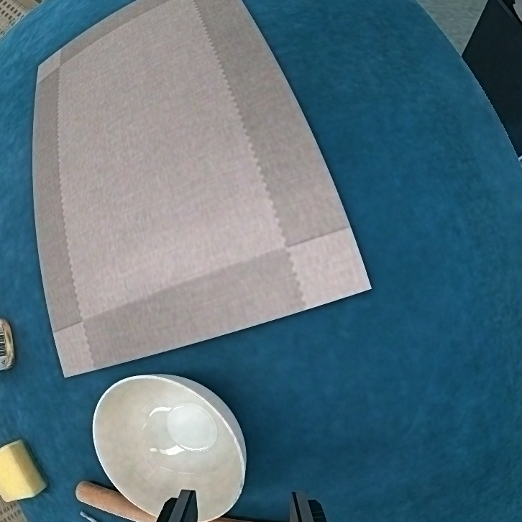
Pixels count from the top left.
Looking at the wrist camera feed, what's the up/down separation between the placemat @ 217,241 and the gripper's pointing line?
up by 0.152 metres
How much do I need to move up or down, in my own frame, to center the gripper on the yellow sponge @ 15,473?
down by 0.109 metres
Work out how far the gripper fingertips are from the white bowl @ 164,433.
about 0.132 metres
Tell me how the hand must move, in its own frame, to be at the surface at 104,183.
left by 0.137 metres, then up by 0.217 metres, then forward by 0.127 metres
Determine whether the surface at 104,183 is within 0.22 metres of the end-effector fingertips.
no
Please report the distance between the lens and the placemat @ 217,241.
about 0.240 metres
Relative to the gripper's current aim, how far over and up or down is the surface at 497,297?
right by 0.197 metres, then up by 0.108 metres
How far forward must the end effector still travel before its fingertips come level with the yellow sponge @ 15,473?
about 0.129 metres
